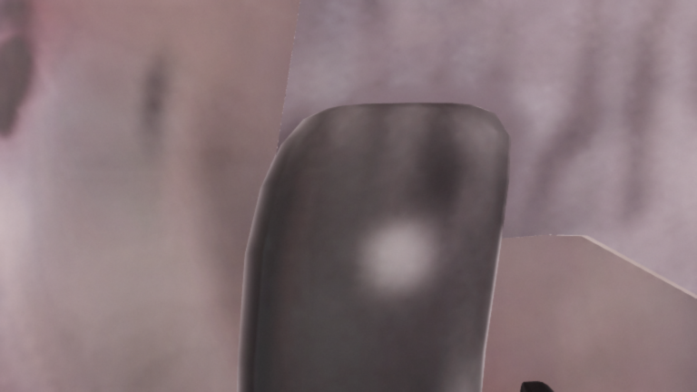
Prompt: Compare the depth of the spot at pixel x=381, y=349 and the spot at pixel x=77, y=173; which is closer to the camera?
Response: the spot at pixel x=381, y=349

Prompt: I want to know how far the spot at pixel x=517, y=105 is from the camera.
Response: around 11 centimeters

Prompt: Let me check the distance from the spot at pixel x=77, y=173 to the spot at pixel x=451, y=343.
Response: around 10 centimeters

